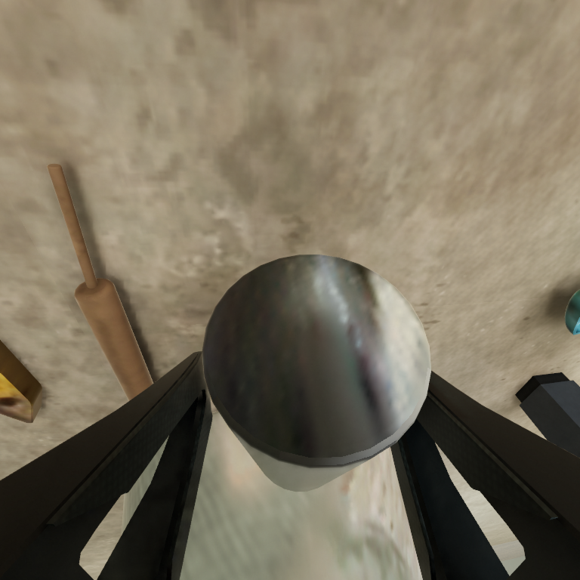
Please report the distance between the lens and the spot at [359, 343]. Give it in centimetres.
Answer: Somewhere near 7 cm.
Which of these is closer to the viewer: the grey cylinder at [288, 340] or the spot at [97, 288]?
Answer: That would be the grey cylinder at [288, 340].
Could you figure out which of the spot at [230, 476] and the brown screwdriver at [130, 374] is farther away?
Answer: Looks like the spot at [230, 476].
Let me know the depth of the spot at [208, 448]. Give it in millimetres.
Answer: Depth: 251 mm.
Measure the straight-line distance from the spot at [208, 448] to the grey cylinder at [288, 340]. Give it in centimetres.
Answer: Just about 23 cm.
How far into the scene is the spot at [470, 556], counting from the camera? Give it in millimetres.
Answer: Estimated at 67 mm.
